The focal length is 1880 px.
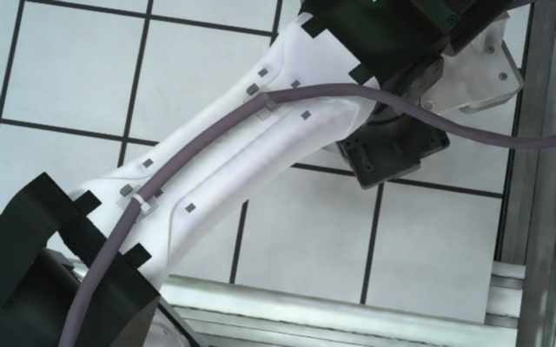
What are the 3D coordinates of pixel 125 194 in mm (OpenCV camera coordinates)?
(-79, 11, 969)

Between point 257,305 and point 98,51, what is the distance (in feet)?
0.764

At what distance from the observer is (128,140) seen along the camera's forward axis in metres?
1.439

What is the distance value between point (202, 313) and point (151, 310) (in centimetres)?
47.3

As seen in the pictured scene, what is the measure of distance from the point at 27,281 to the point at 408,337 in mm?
481

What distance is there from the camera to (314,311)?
4.678ft

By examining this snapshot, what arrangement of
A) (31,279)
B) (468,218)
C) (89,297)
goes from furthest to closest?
(468,218) → (31,279) → (89,297)

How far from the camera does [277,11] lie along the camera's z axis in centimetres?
145.7

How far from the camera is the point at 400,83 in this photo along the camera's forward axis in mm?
1056

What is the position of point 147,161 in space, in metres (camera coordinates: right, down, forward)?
(-0.069, -0.006, 0.986)

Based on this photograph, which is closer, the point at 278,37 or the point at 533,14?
the point at 278,37

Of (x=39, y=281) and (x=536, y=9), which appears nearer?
(x=39, y=281)

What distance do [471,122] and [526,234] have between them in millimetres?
108

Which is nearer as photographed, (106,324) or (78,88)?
(106,324)

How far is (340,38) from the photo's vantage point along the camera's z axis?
1.036 metres

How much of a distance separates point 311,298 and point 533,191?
0.200 meters

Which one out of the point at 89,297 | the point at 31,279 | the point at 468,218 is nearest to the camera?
the point at 89,297

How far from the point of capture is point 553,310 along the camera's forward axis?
1.460 m

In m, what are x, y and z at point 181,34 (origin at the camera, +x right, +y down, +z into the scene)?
(-0.075, -0.108, 1.456)

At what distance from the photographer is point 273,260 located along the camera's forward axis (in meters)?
1.415

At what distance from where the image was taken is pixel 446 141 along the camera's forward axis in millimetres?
1239

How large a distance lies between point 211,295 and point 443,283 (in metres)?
0.177

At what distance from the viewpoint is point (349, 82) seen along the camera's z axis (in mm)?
1026
